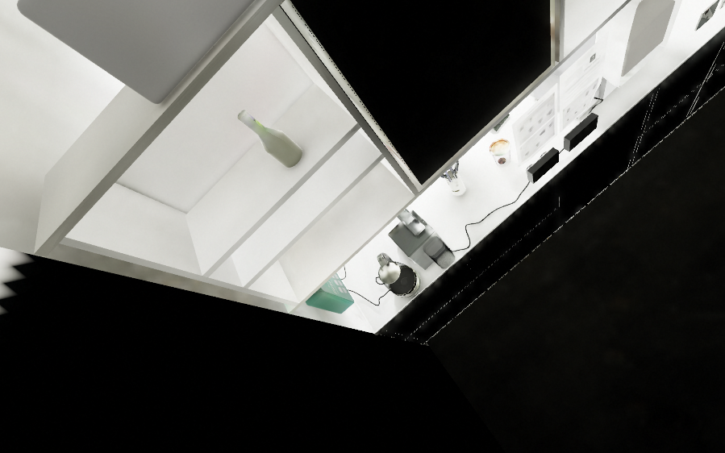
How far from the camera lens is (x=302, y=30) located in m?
0.682

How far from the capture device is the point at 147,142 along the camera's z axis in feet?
1.929

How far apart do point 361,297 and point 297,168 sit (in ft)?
3.760

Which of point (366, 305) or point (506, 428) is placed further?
point (506, 428)

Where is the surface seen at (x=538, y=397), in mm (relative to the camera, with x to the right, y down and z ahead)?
(1101, 1072, 1958)

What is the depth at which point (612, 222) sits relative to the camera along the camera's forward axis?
211.5 cm

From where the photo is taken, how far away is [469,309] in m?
2.358

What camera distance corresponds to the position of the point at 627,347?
184.0cm

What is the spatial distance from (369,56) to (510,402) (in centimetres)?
220.6

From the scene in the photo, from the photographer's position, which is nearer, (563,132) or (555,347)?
(563,132)

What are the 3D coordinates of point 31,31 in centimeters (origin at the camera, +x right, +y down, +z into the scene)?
(-121.2, -71.3, 124.3)

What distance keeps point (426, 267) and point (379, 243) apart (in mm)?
344

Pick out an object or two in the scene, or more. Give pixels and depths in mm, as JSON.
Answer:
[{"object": "electric kettle", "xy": [395, 278], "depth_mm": 1501}, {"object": "grey-green bottle", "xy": [271, 138], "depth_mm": 764}]

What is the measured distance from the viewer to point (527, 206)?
5.338 ft

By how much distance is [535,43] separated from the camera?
0.921 meters

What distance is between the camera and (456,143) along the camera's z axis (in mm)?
1038

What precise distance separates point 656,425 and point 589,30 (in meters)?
2.007

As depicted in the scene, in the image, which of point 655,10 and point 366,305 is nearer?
point 655,10
